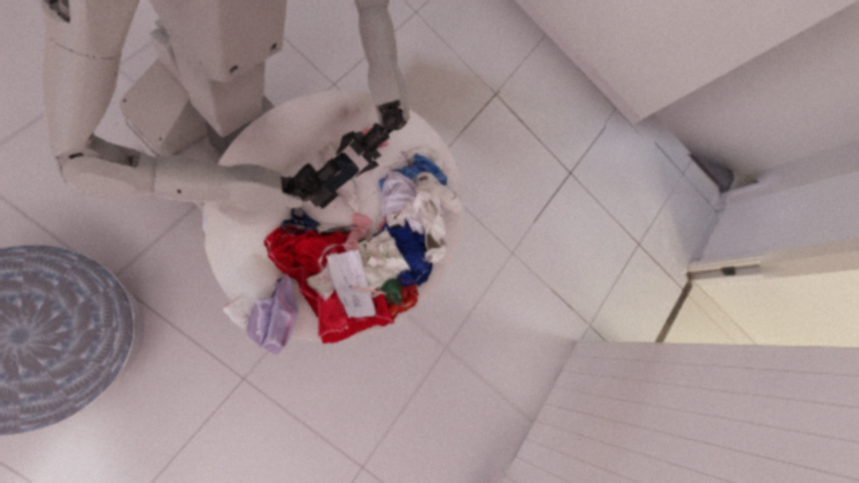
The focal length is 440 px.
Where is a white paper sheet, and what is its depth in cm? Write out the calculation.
Position in the image: (353, 273)
Opposite edges: (342, 252), (360, 317)
Size in the image = √((360 − 342)² + (317 − 252)²) = 67 px
Actual size ≈ 21.7 cm
Distance = focal length × actual size / size in the image = 440 × 21.7 / 67 = 142.5 cm
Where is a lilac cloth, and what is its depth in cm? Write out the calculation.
Position in the image: (271, 315)
Opposite edges: (261, 347), (289, 276)
Size in the image = √((289 − 261)² + (347 − 276)²) = 76 px
Actual size ≈ 22.1 cm
Distance = focal length × actual size / size in the image = 440 × 22.1 / 76 = 127.9 cm
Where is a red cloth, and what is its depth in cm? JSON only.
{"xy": [305, 258], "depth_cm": 140.7}
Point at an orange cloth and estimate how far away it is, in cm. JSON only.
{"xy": [408, 293], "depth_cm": 149.2}
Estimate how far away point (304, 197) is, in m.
1.157
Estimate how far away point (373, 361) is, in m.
2.090
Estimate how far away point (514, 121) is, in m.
2.675
